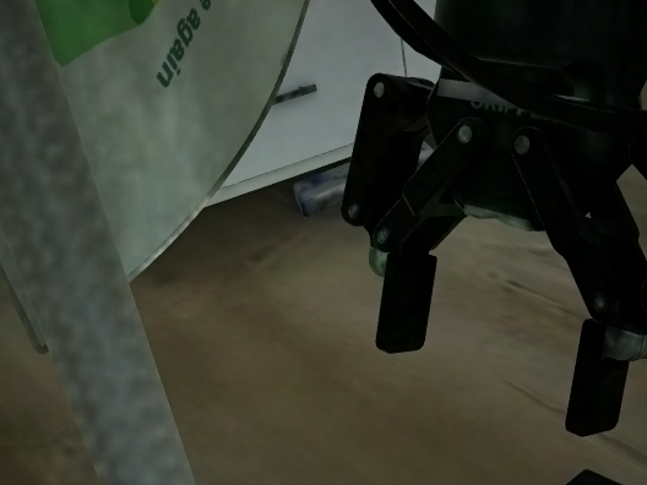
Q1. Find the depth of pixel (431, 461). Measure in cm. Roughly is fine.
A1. ~114cm

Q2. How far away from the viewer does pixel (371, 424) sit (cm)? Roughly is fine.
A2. ~123cm

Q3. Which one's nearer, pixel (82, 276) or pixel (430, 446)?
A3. pixel (82, 276)

